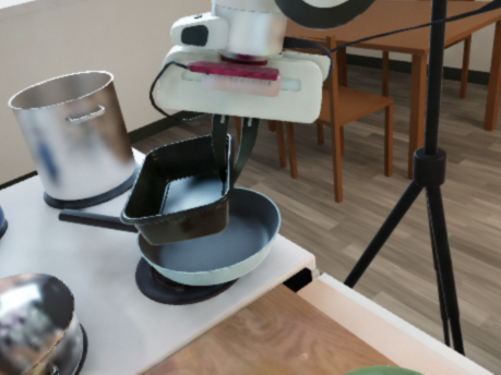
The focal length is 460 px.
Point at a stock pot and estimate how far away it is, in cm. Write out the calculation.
Pixel: (78, 136)
Endpoints: (28, 149), (125, 123)
Apparent span = √((125 - 28)² + (149 - 123)²) = 100 px
Real span ≈ 21.6 cm
Depth = focal length · real span / apparent span = 460 · 21.6 / 100 = 99.4 cm
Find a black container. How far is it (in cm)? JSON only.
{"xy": [187, 205], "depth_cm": 65.2}
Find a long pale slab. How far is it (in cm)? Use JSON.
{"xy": [406, 327], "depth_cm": 64.0}
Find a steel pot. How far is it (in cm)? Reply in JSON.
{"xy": [55, 360], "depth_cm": 56.7}
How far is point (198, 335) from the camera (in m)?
0.659
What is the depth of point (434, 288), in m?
1.842
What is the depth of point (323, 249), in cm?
216.6
